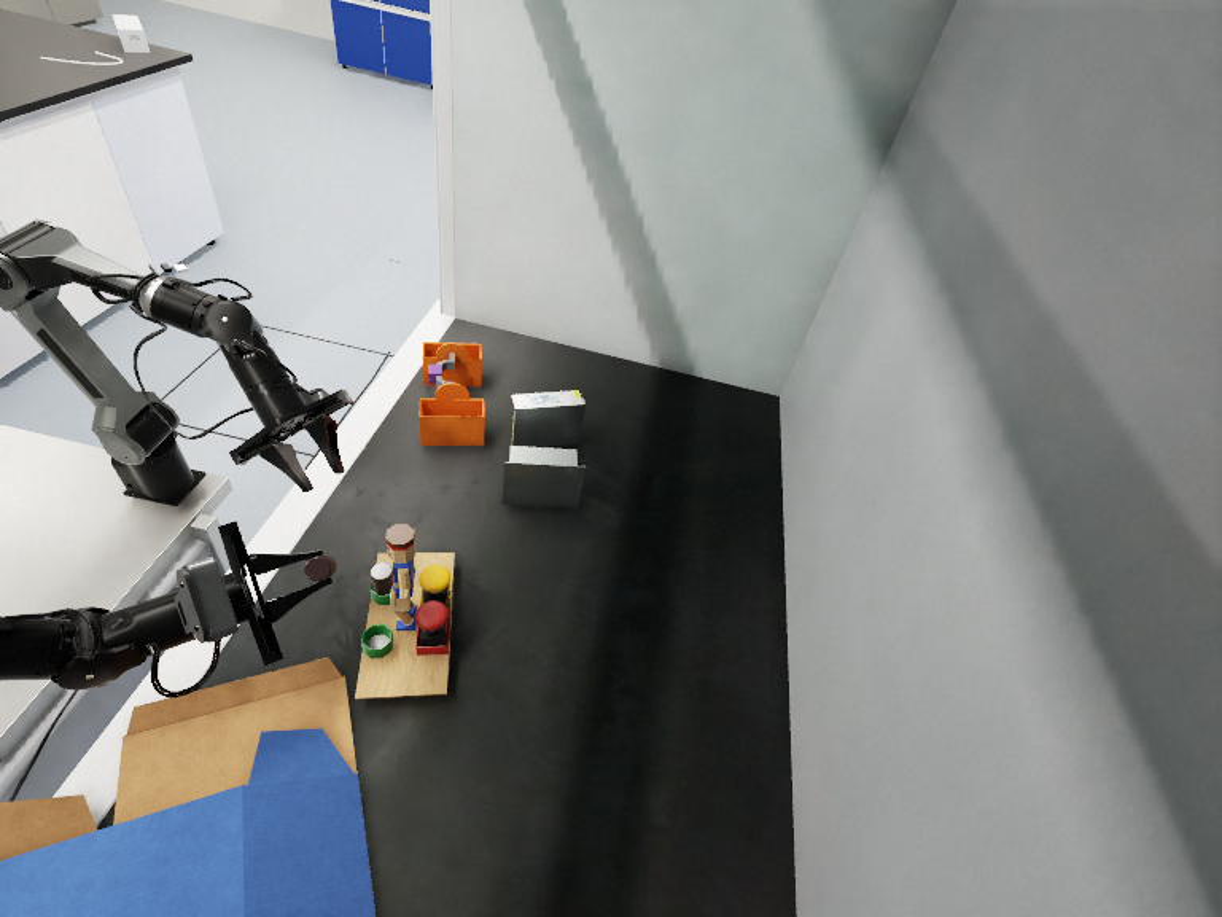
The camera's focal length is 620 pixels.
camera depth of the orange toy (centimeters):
115.4
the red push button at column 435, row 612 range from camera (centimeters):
77.8
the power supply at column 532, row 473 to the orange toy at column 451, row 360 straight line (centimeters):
31.3
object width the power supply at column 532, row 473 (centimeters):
12.6
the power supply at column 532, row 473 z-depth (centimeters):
99.0
